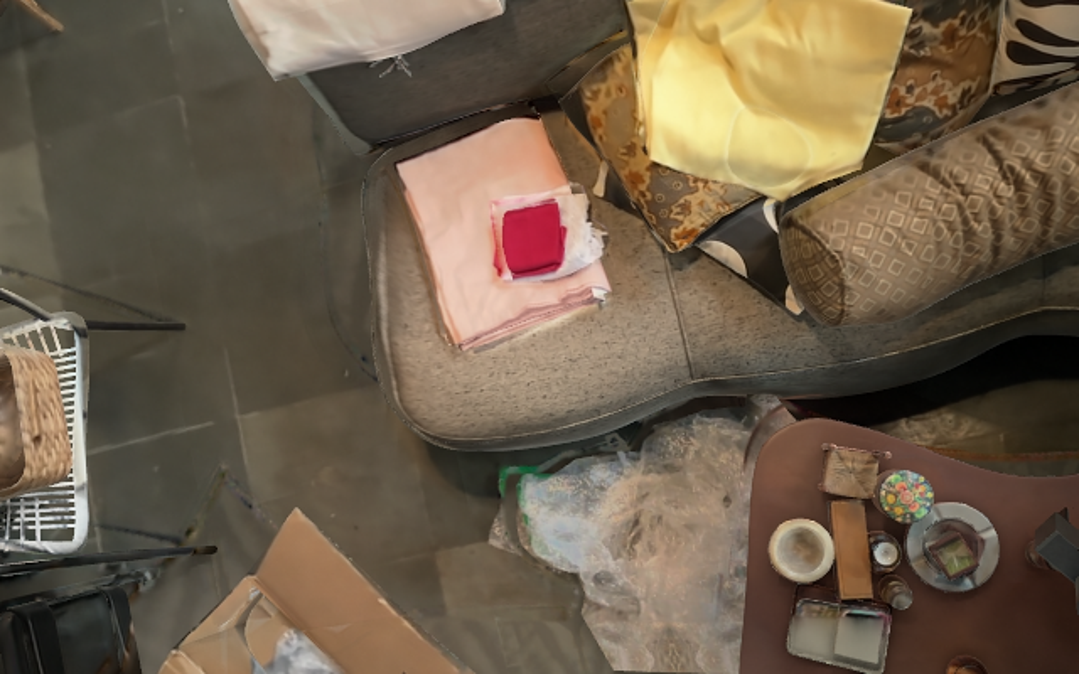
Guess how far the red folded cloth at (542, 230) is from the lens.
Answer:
195 centimetres
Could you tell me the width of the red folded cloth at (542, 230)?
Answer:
12 centimetres
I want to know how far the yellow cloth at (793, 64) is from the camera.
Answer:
169 centimetres
